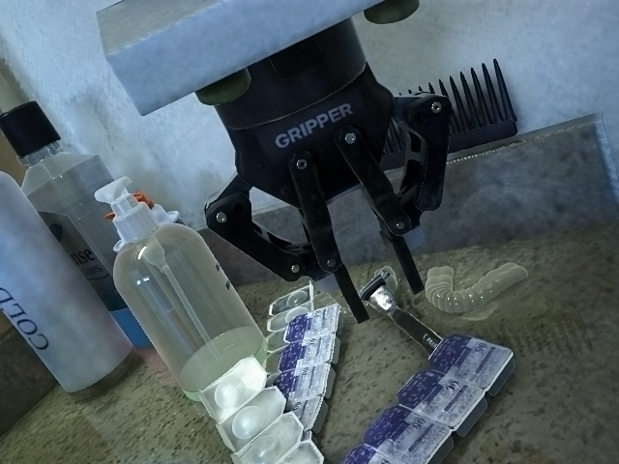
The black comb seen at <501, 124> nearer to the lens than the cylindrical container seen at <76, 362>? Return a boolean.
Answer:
true
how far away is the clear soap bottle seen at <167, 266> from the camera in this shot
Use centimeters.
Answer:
The clear soap bottle seen at <167, 266> sits about 36.3 cm away.
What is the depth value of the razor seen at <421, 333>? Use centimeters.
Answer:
I'd estimate 33.9 cm.
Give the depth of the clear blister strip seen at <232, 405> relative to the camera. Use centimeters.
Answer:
The camera is 34.8 cm from the clear blister strip seen at <232, 405>.
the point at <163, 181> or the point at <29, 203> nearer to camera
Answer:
Closer: the point at <29, 203>
